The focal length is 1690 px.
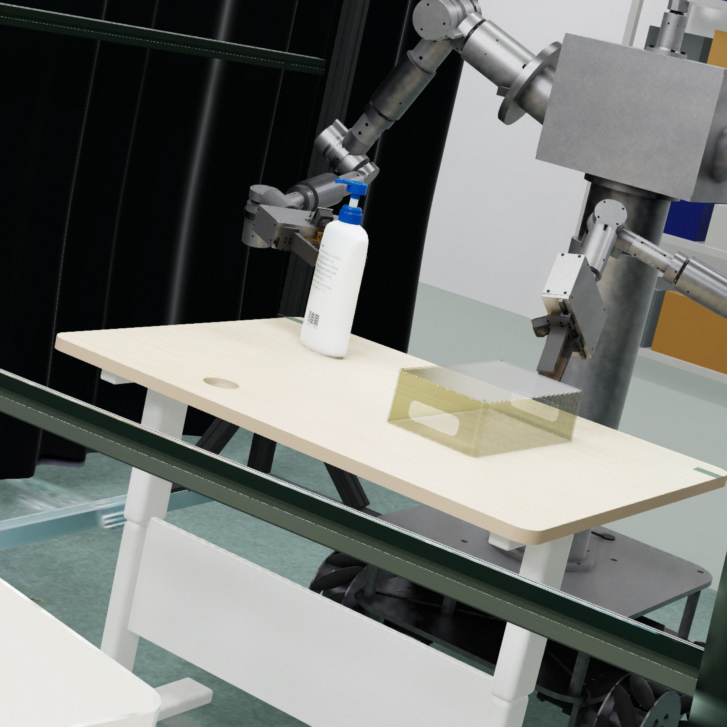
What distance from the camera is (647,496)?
7.274 ft

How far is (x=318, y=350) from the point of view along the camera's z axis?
2.610 metres

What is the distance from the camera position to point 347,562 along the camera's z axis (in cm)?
305.6

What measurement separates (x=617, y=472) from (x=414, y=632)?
27.93 inches

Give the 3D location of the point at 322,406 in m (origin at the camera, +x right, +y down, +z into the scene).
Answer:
(-0.055, 0.059, 2.307)

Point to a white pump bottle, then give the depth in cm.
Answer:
(327, 327), 259.6 cm

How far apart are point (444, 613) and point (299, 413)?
84.8 cm

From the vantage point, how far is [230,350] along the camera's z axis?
2.508 m

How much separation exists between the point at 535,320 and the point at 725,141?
0.463 metres

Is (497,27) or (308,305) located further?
(497,27)

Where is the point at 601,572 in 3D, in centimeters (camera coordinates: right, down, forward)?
(41.4, 36.5, 294.4)

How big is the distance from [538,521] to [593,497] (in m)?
0.173

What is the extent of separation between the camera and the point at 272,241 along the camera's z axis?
104.71 inches

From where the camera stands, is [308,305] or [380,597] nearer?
[308,305]

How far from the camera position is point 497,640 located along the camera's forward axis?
290.6 cm

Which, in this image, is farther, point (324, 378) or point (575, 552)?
point (575, 552)

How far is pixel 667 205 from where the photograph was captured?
2.814 metres

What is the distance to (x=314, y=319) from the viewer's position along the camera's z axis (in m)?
2.615

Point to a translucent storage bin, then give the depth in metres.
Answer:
(527, 421), 2.295 metres
